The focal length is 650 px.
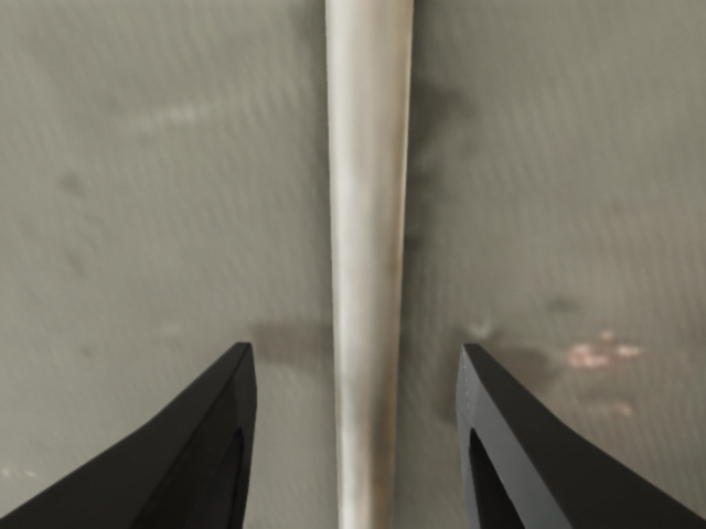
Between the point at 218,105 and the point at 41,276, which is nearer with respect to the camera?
the point at 218,105

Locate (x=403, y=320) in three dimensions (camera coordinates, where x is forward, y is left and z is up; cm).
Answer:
(14.2, -1.1, -1.2)

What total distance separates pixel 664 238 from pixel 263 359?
0.090 metres

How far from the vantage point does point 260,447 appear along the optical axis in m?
0.166

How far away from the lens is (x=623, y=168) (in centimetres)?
12.2

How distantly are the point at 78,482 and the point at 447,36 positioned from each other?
0.087 m

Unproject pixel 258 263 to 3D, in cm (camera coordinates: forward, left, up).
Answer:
(13.5, 2.0, 0.0)

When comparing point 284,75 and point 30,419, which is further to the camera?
point 30,419

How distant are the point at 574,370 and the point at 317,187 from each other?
0.244 ft

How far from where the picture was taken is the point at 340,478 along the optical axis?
0.147 meters

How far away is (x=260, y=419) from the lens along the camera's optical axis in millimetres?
160

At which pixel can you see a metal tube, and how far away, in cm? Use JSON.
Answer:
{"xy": [367, 240], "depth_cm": 10.9}

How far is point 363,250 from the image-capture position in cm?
11.0

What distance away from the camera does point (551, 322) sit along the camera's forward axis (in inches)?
5.58

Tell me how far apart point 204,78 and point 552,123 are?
63 mm

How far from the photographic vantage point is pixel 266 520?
0.597 feet

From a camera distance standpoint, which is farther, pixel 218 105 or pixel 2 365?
pixel 2 365

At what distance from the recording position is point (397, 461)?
0.167m
